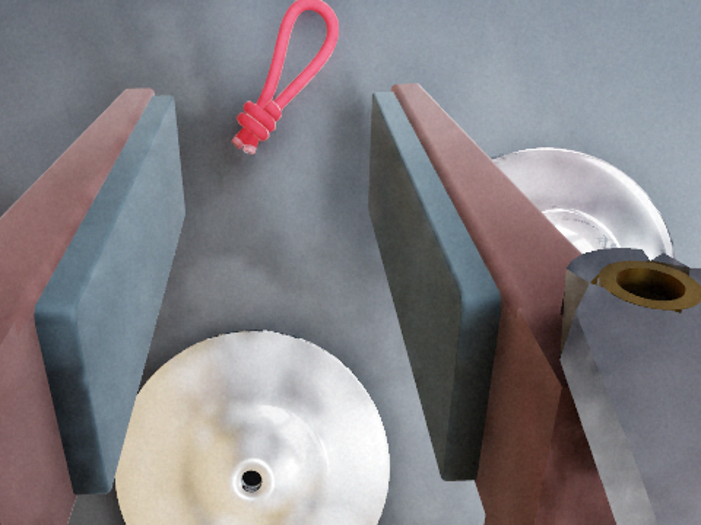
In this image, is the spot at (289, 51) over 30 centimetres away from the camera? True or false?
False
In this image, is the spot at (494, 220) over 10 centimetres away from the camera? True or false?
False
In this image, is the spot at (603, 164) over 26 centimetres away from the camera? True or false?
False
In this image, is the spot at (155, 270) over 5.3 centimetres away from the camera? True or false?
True
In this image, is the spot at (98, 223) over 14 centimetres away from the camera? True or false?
False
